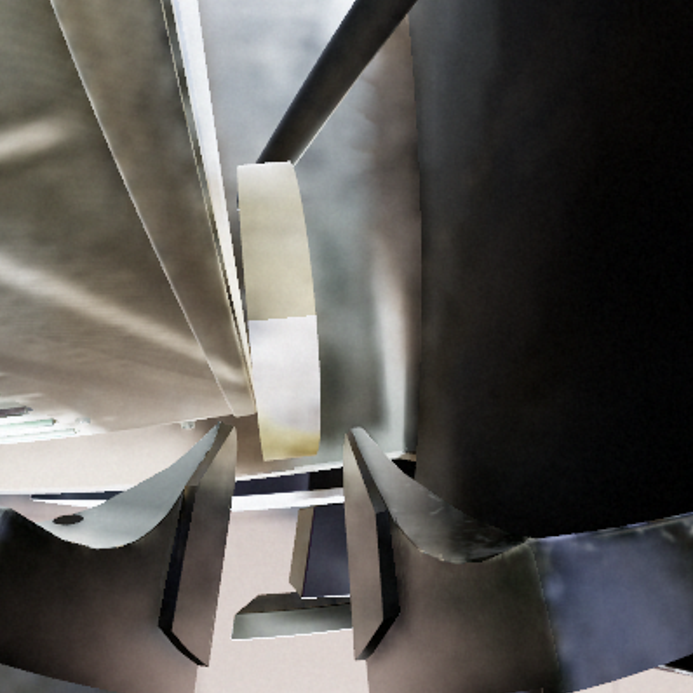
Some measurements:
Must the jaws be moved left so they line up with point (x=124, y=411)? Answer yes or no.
yes

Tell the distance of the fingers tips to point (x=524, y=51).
4.6 inches

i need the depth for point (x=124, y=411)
6.1 inches

